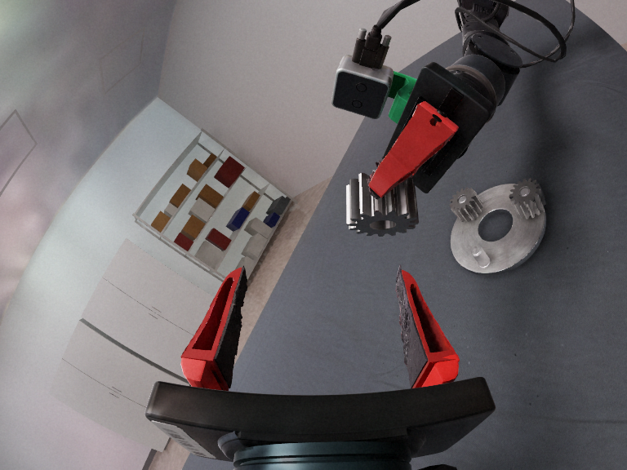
Is it point x=328, y=387 or point x=531, y=210 that's closer to the camera? Return JSON. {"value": "point x=531, y=210"}
What depth would a depth sensor at the camera report for point x=391, y=364 in mm? Return JSON. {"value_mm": 322}
does point x=536, y=299 sit closer to the lens than point x=520, y=222 does
Return JSON. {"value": true}
What is the true 3D distance from the silver carrier plate at x=518, y=248 to the metal gear at x=520, y=203 in mm? Return JSON. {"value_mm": 50}
I need to know if the metal gear at x=520, y=203 is closer than 100 millimeters to the camera. Return JSON. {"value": false}
From where the camera stands, is point x=322, y=419 or the silver carrier plate at x=518, y=248 closer? Return JSON. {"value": "point x=322, y=419"}
Find the depth of point x=438, y=135. Use mm. Return JSON. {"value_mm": 143}
